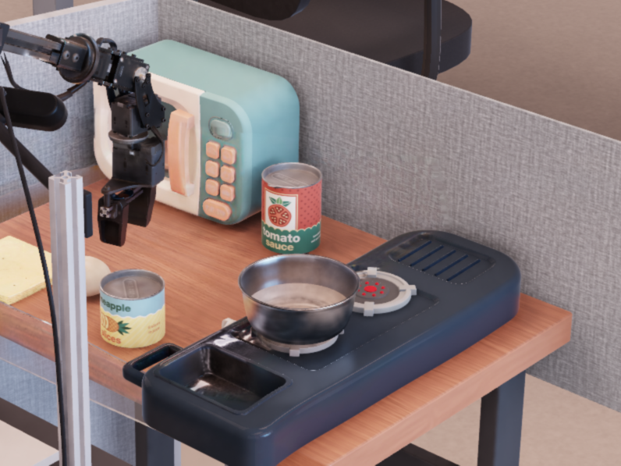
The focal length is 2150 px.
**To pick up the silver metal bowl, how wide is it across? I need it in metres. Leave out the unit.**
0.11

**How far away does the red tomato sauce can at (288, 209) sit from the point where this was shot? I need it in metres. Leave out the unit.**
2.31

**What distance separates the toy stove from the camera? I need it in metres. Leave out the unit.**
2.21

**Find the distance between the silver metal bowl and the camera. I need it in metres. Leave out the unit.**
2.13

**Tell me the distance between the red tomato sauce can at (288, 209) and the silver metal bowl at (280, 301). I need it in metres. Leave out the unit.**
0.20

